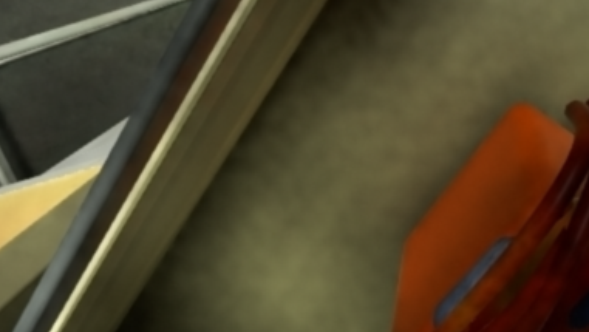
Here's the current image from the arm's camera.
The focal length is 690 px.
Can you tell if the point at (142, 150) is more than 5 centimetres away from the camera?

yes

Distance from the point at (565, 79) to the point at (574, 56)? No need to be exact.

1 centimetre

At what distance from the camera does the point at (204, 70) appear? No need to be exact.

16 centimetres

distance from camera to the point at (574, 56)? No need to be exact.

30 centimetres

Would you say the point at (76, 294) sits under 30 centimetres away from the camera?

yes

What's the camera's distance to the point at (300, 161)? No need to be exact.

35 centimetres

